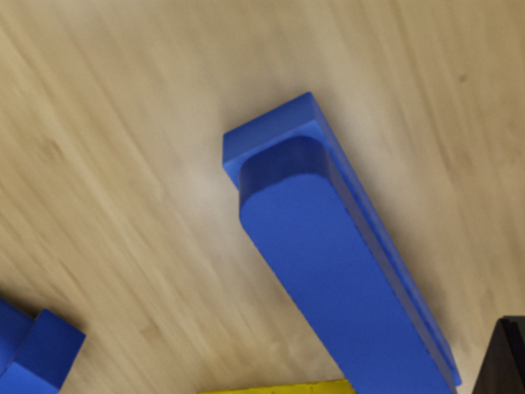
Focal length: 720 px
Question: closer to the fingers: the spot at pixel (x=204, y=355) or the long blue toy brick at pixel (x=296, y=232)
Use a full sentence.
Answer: Measured against the spot at pixel (x=204, y=355) and the long blue toy brick at pixel (x=296, y=232), the gripper tips sit closer to the long blue toy brick at pixel (x=296, y=232).

